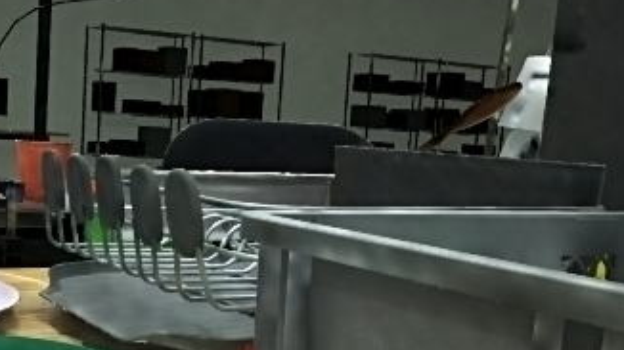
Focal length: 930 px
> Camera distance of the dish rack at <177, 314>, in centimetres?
roughly 70 cm
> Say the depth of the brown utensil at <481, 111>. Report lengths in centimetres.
roughly 90 cm
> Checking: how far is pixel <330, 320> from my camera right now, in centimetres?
roughly 50 cm
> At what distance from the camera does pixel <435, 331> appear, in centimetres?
roughly 44 cm
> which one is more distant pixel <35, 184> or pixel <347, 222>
pixel <35, 184>
